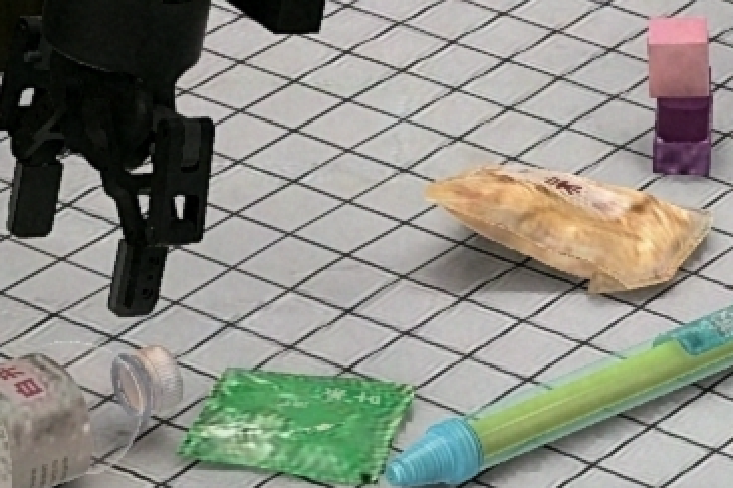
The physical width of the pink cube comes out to 0.03 m.
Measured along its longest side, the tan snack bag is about 0.14 m.
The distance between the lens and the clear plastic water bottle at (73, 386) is 2.27 m.
